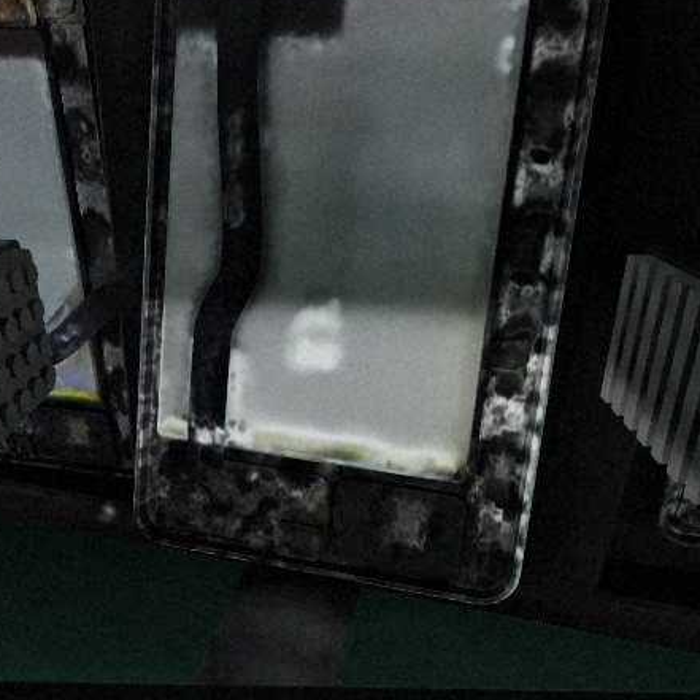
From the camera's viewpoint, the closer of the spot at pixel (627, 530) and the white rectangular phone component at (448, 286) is the white rectangular phone component at (448, 286).
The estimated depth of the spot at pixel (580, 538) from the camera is 14.2 centimetres.
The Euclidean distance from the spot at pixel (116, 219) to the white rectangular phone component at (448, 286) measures 7.5 centimetres.
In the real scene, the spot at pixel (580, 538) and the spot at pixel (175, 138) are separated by 12.0 centimetres, point to point.
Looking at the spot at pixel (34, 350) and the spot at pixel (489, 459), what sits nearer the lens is the spot at pixel (34, 350).
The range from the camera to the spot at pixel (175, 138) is 11.2 centimetres.
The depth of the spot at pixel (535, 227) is 10.5 centimetres.
